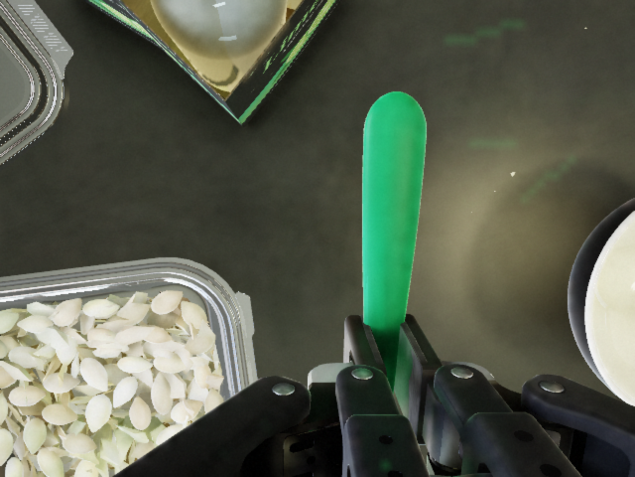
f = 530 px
The green spoon near [381, 240] has a depth from the camera of 5.8 inches.
From the lens, the pumpkin seed near [20, 356] is about 9.7 inches away.
Between point [232, 43] and point [248, 389], the greater distance from the camera belongs to point [232, 43].
The estimated depth of point [392, 373] from the camera is 6.2 inches.
